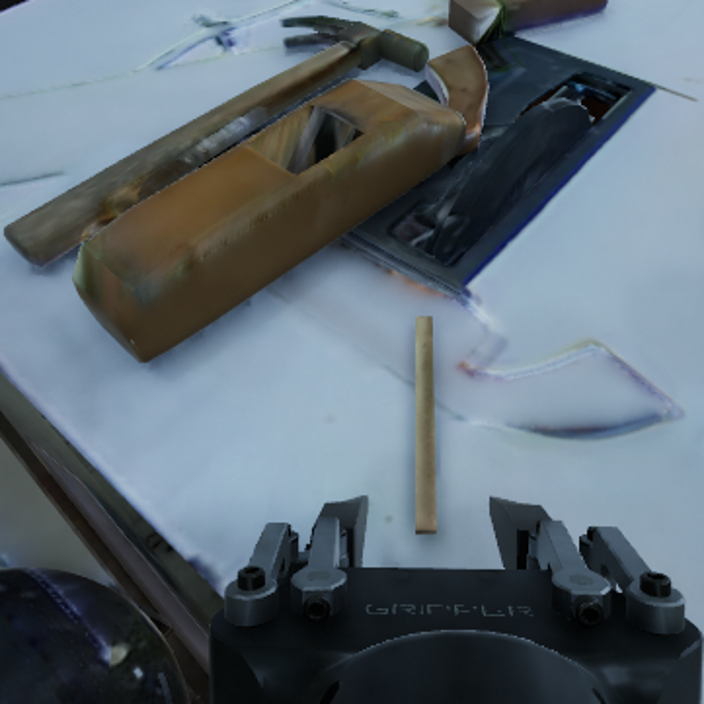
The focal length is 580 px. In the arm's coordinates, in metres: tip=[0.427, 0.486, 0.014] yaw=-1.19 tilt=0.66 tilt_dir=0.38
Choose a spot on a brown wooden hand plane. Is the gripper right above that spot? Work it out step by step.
Brown wooden hand plane: at (272, 227)
Where the gripper would land: (426, 513)
Error right in the image ≈ -0.077 m
Error up in the image ≈ 0.133 m
Image right, in the arm's axes = (cos(yaw), sin(yaw)) = (cos(-1.19), sin(-1.19)) = (0.372, -0.928)
Image up, in the arm's axes = (-sin(yaw), cos(yaw)) = (0.928, 0.372)
Move = error right · image right + error up · image up = -0.077 · (0.372, -0.928) + 0.133 · (0.928, 0.372) = (0.095, 0.121) m
Goal = tip + move = (0.427, 0.486) + (0.095, 0.121) = (0.522, 0.607) m
Length of the move = √(0.095² + 0.121²) = 0.154 m
Lined up (within 0.02 m)? 0.154 ≥ 0.02, so no
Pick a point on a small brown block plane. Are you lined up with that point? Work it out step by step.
Small brown block plane: at (531, 10)
Where the gripper would land: (426, 513)
Error right in the image ≈ 0.089 m
Error up in the image ≈ 0.404 m
Image right, in the arm's axes = (cos(yaw), sin(yaw)) = (cos(-1.19), sin(-1.19)) = (0.372, -0.928)
Image up, in the arm's axes = (-sin(yaw), cos(yaw)) = (0.928, 0.372)
Move = error right · image right + error up · image up = 0.089 · (0.372, -0.928) + 0.404 · (0.928, 0.372) = (0.408, 0.068) m
Goal = tip + move = (0.427, 0.486) + (0.408, 0.068) = (0.835, 0.554) m
Length of the move = √(0.408² + 0.068²) = 0.414 m
Lined up (within 0.02 m)? 0.414 ≥ 0.02, so no
